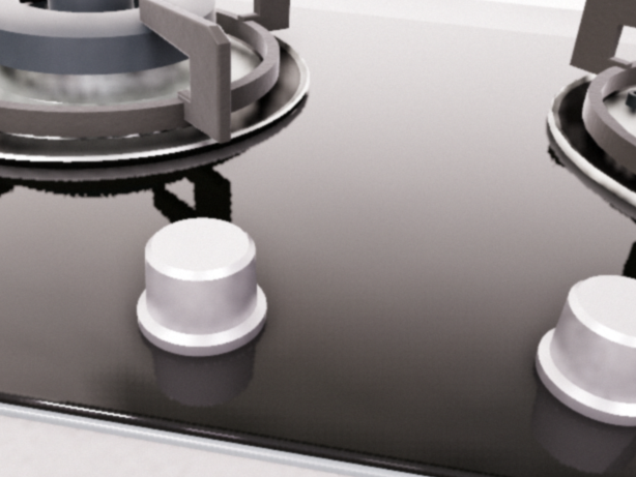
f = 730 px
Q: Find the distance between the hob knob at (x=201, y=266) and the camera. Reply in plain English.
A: 213 mm.
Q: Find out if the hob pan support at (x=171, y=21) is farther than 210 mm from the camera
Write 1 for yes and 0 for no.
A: 1
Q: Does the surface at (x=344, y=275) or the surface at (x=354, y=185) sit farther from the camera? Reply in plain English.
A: The surface at (x=354, y=185), it's more distant.
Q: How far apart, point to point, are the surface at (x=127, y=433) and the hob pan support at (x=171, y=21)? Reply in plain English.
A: It comes to 193 mm.
